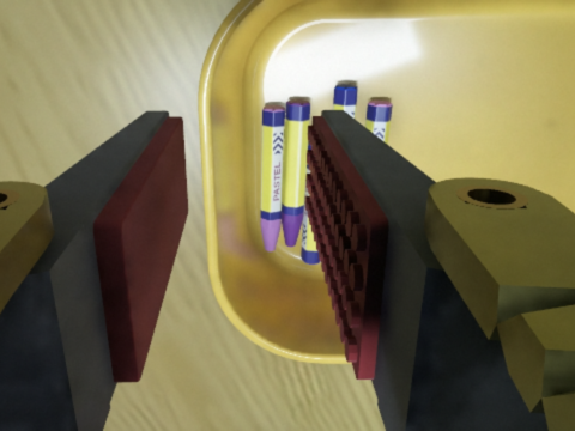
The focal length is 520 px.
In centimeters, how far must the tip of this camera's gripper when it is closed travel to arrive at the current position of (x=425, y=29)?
16.3

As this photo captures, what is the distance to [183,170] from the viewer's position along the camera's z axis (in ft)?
0.348

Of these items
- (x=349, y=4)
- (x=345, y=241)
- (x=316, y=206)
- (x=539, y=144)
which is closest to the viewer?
(x=345, y=241)

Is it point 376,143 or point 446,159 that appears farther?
point 446,159

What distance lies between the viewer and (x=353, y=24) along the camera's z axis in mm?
234

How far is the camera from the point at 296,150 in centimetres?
24.6

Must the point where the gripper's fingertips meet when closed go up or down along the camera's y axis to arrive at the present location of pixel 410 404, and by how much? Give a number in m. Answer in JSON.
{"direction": "down", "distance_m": 0.028}

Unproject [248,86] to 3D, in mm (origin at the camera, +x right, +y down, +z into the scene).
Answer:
(-18, -60, 242)

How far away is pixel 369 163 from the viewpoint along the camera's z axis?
0.072 metres

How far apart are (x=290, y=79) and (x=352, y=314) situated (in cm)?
19.7

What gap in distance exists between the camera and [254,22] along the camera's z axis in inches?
7.82

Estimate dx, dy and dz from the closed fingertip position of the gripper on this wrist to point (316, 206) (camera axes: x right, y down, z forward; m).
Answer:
(0.014, 0.008, -0.014)

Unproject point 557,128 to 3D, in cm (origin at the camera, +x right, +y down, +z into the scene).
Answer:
(12.8, -4.1, 25.3)

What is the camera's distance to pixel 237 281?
0.770ft

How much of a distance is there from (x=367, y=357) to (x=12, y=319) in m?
0.039

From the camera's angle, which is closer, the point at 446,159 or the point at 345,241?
the point at 345,241

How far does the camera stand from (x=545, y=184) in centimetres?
26.5

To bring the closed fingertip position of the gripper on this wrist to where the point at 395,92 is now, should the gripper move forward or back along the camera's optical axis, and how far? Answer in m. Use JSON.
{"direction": "forward", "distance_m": 0.138}

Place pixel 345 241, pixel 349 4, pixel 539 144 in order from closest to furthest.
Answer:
pixel 345 241, pixel 349 4, pixel 539 144

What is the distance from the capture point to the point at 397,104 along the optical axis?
24.9cm

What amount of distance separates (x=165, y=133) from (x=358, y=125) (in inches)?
1.36

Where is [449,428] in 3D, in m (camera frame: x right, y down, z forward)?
(0.015, 0.020, 0.050)

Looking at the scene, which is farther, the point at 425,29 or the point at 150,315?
the point at 425,29

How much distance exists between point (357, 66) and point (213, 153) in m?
0.088

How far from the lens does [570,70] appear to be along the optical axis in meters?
0.243

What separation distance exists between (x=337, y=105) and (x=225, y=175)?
63 millimetres
